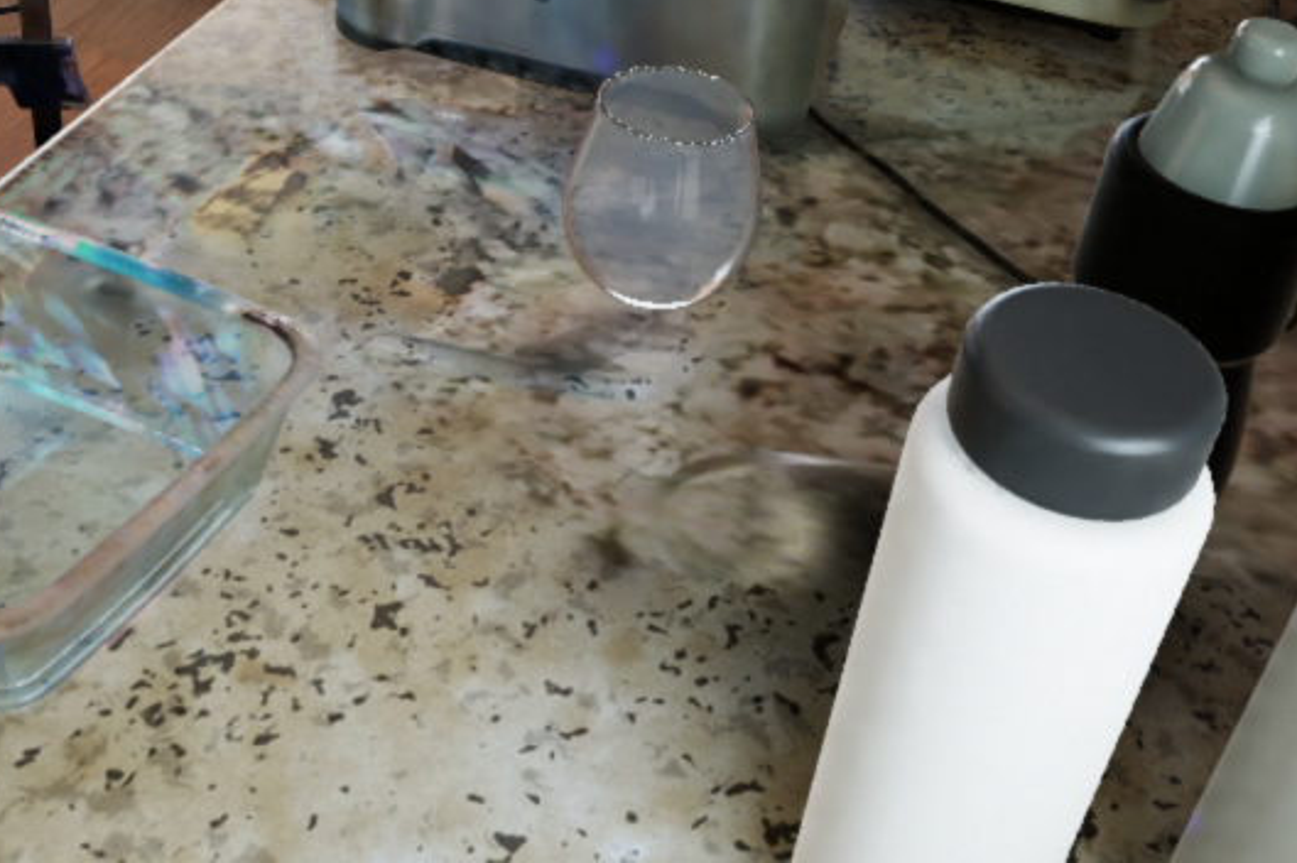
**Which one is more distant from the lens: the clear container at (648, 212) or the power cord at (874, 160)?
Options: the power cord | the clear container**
the power cord

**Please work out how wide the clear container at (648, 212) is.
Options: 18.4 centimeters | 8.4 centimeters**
8.4 centimeters

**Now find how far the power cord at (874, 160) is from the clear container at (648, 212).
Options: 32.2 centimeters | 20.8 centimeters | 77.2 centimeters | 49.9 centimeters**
20.8 centimeters

